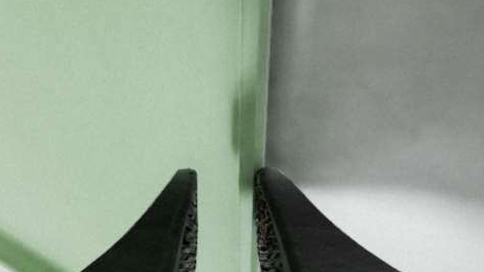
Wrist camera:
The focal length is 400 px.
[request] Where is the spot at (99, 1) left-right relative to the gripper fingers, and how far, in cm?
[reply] left by 4.4
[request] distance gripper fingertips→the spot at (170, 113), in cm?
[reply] 4.1
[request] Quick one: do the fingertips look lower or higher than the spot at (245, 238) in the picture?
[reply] higher
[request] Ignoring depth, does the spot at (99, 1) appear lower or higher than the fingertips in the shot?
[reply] higher
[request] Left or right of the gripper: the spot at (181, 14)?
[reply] left
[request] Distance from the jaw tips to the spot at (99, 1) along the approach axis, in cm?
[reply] 5.1
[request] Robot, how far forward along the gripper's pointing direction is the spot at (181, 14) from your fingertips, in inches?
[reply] 1.2
